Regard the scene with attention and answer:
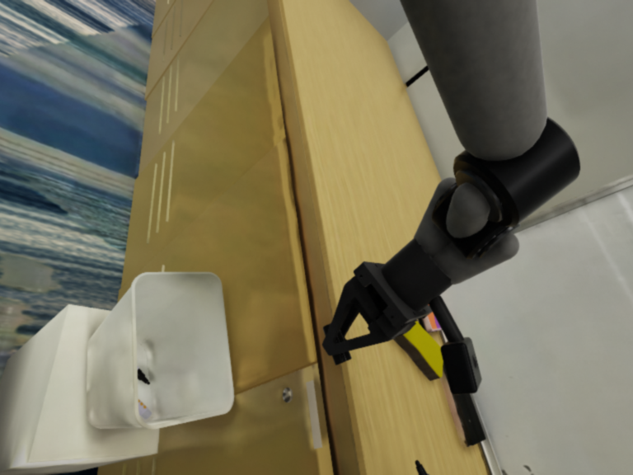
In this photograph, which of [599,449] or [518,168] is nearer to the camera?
[518,168]

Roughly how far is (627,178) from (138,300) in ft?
2.649

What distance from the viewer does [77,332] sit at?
0.674 m

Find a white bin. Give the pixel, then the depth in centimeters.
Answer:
(177, 359), 69.0 centimeters

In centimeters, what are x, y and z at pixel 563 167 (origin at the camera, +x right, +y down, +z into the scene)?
(15.7, -4.4, 23.1)

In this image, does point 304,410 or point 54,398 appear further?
point 54,398

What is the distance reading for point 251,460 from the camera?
1.786ft

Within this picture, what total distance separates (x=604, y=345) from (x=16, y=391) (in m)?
1.026

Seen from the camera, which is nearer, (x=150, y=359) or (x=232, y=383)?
(x=232, y=383)

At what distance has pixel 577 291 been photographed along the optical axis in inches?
22.21

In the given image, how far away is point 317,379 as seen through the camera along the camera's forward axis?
49.5 cm

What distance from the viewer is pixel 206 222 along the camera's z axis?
2.793ft

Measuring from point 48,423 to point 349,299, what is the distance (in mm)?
542

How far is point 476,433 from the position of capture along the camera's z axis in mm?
565

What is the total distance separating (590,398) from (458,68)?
1.849 feet

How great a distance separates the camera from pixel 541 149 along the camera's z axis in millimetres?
228

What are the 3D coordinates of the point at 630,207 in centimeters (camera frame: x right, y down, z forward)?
(48.0, -4.6, 55.0)

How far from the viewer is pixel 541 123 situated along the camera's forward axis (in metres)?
0.213
